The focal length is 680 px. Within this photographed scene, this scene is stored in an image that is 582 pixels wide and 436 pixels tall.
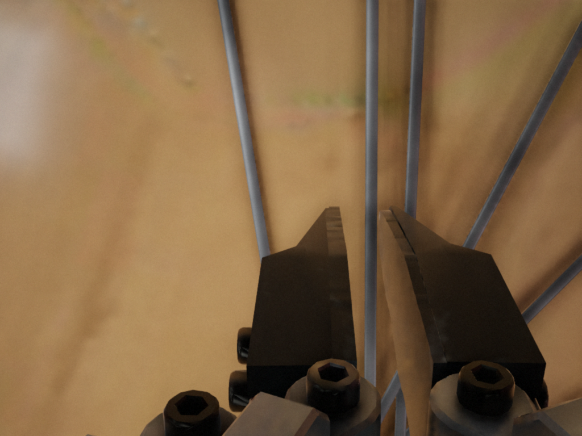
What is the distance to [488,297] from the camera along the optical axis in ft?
0.29

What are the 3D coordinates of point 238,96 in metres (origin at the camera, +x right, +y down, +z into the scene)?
(-0.011, -0.026, 0.145)

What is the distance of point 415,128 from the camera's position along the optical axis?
14.1 cm

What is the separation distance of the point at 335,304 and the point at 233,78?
0.07 m

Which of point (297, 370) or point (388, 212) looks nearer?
point (297, 370)

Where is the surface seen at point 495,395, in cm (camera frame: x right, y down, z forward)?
(1.9, 1.7, 6.3)

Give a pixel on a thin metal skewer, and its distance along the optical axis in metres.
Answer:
(369,122), 0.137 metres

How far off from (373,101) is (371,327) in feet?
0.15

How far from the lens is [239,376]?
85 mm

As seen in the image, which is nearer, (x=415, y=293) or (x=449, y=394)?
(x=449, y=394)

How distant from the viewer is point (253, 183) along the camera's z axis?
147 mm

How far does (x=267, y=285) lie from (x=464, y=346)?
0.03 m

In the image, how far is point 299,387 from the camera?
0.07 metres

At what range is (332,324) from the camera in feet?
0.27

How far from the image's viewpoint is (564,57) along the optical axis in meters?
0.14

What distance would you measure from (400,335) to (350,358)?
0.095ft

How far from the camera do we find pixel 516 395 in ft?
0.22
